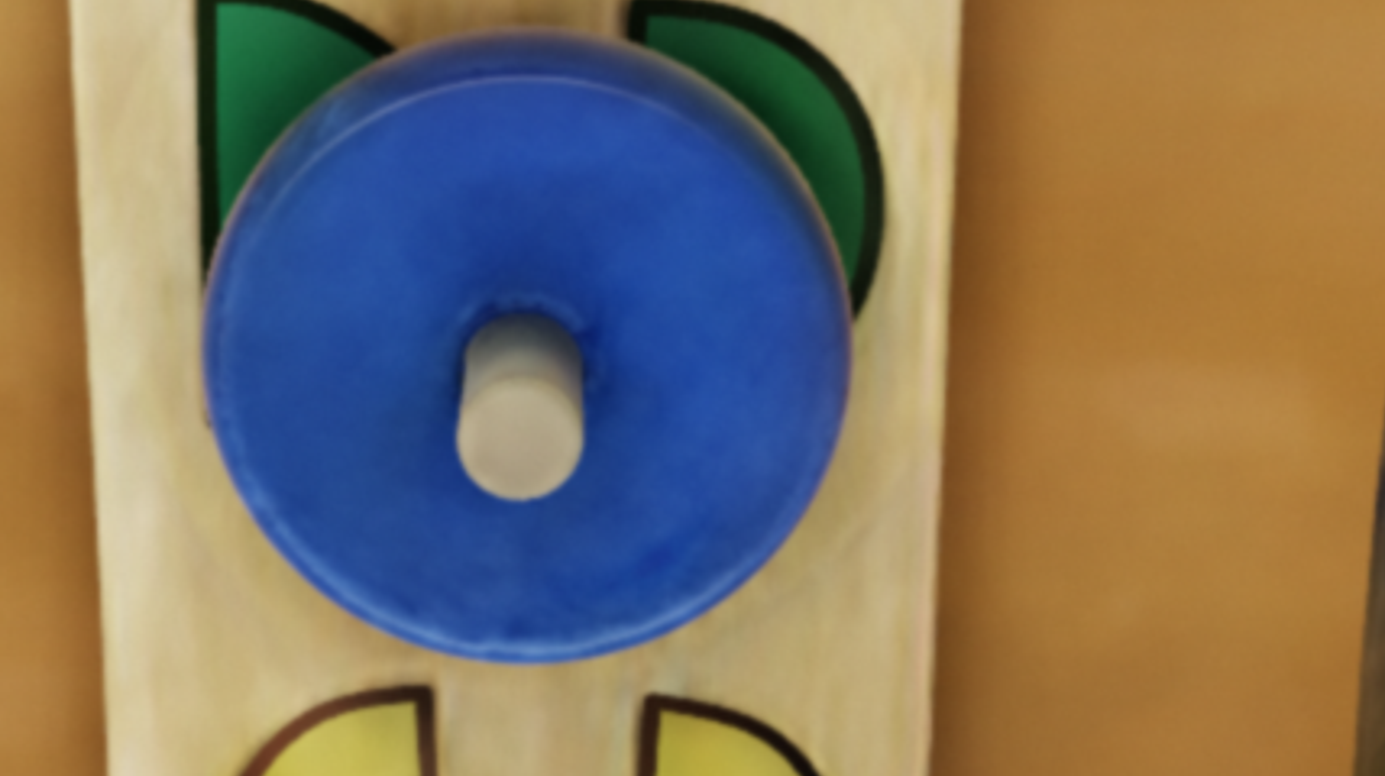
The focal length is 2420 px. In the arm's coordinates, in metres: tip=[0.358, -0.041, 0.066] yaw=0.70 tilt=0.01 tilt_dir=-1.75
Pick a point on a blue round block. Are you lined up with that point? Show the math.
Blue round block: at (483, 143)
Spot straight below the gripper: (496, 304)
Error right in the image ≈ -0.001 m
Error up in the image ≈ 0.009 m
Image right, in the arm's axes = (cos(yaw), sin(yaw)) = (cos(0.70), sin(0.70)) = (0.765, 0.644)
Image up, in the arm's axes = (-sin(yaw), cos(yaw)) = (-0.644, 0.765)
Move = error right × image right + error up × image up = -0.001 × (0.765, 0.644) + 0.009 × (-0.644, 0.765) = (-0.007, 0.006) m
Goal = tip + move = (0.358, -0.041) + (-0.007, 0.006) = (0.351, -0.035) m
Distance to move = √((-0.007)² + 0.006²) = 0.009 m
Lined up (within 0.02 m)? 0.009 < 0.02, so yes
